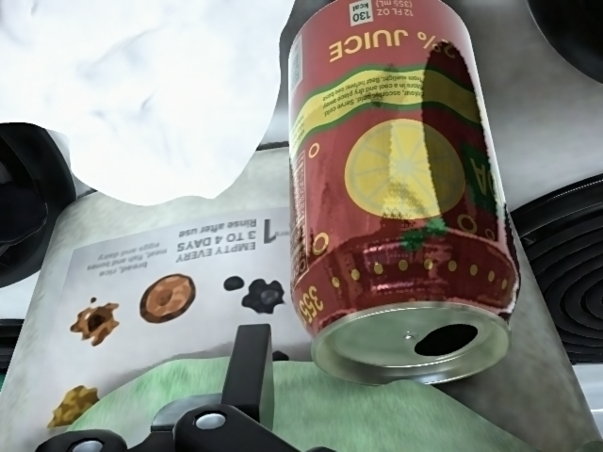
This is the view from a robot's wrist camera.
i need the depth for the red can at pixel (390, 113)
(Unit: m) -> around 0.198m
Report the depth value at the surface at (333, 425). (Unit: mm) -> around 207mm
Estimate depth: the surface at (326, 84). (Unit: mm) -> around 215mm
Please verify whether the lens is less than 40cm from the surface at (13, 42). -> yes
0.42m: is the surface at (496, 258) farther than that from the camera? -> no
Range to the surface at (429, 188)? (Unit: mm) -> around 184mm
